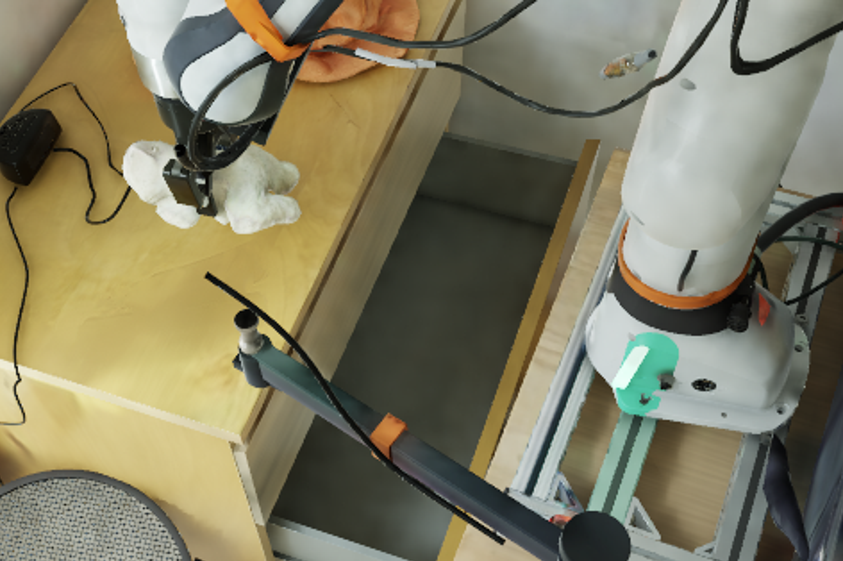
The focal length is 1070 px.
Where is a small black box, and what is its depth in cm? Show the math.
Pixel: (18, 158)
Endpoints: (2, 175), (45, 109)
Span in pixels = √((45 − 2)² + (175 − 109)²) = 79 px
Actual span ≈ 10.2 cm
Depth = focal length × actual span / span in pixels = 1070 × 10.2 / 79 = 138.2 cm
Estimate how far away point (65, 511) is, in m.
1.45
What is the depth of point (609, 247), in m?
1.22
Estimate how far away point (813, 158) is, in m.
1.62
